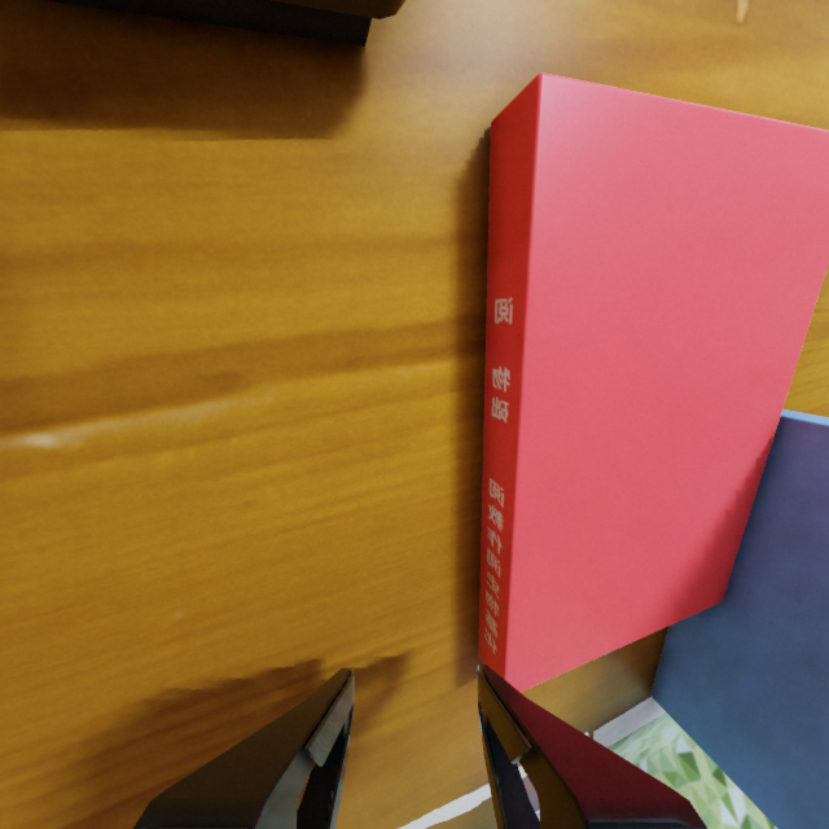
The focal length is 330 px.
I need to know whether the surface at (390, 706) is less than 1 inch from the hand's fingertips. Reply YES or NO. NO
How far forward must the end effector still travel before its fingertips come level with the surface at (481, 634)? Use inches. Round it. ~2 inches
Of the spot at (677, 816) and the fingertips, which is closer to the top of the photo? the fingertips
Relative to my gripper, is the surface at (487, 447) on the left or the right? right
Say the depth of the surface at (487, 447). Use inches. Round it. ~5 inches
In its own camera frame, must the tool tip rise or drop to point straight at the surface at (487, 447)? up
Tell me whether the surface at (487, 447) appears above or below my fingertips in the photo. above
